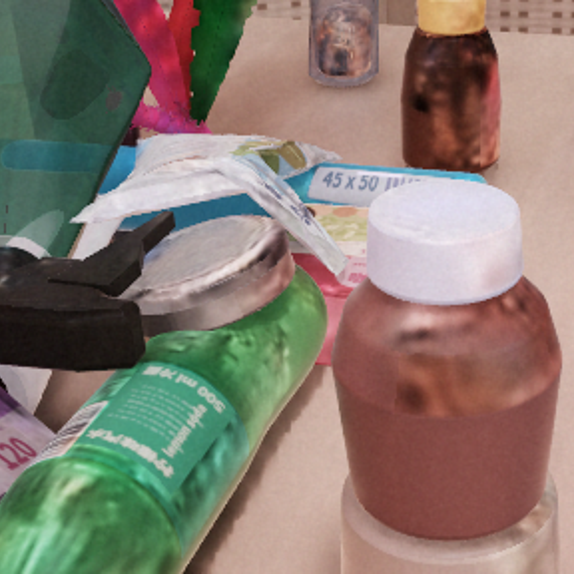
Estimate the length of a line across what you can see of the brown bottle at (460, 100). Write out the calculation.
Actual size ~ 6.1 cm
Endpoints: (400, 100), (502, 100)
Apparent size = 502 - 400 = 102 px
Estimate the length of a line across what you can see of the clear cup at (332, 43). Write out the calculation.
Actual size ~ 5.2 cm
Endpoints: (308, 43), (378, 43)
Apparent size = 378 - 308 = 70 px
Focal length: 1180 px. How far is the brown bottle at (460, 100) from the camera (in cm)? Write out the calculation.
Depth = focal length * actual size / apparent size = 1180 * 6.1 / 102 = 70.6 cm
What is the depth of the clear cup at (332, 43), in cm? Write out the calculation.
Depth = focal length * actual size / apparent size = 1180 * 5.2 / 70 = 87.7 cm
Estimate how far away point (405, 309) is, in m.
0.301
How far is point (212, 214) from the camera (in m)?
0.615
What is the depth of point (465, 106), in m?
0.690
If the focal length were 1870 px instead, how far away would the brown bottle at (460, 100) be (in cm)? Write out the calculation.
Depth = focal length * actual size / apparent size = 1870 * 6.1 / 102 = 111.8 cm
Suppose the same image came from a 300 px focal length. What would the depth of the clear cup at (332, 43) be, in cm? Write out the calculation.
Depth = focal length * actual size / apparent size = 300 * 5.2 / 70 = 22.3 cm
